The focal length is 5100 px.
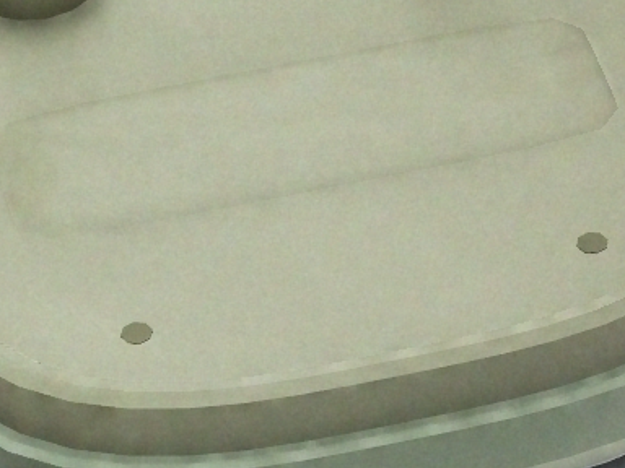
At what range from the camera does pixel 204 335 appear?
560 mm

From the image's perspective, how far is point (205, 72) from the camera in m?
0.594

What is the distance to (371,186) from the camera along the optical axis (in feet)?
1.895

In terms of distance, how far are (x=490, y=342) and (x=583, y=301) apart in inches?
0.51

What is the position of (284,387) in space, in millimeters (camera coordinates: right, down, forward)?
(-3, 17, 552)

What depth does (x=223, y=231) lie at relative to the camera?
0.573 m

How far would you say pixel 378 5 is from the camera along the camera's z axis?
1.974ft

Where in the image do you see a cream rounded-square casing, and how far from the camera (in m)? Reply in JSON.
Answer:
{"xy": [293, 129], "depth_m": 0.583}

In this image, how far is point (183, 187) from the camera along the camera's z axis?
1.893 feet

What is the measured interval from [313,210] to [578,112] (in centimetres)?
3.4

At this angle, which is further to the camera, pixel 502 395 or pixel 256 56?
pixel 256 56

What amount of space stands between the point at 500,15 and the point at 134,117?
0.046m

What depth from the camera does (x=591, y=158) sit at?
22.81 inches

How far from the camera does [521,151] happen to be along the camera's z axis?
1.905ft

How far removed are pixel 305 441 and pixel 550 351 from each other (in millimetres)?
29

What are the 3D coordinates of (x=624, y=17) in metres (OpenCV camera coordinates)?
(0.036, -0.025, 0.598)
